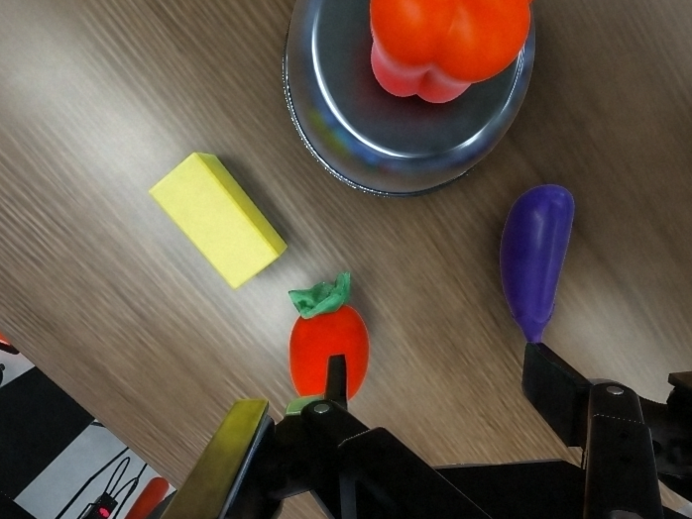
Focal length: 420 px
Query: how far away is the yellow block at (195, 203) from the purple eggplant at (523, 265)
Options: 113 millimeters | 162 millimeters
Result: 162 millimeters
Query: Estimate how far from the lens the yellow block is.
Options: 313 millimeters | 804 millimeters | 502 millimeters | 195 millimeters
Result: 195 millimeters
Query: What size is the yellow block along its longest edge?
Options: 165 millimeters | 99 millimeters | 59 millimeters
Result: 59 millimeters
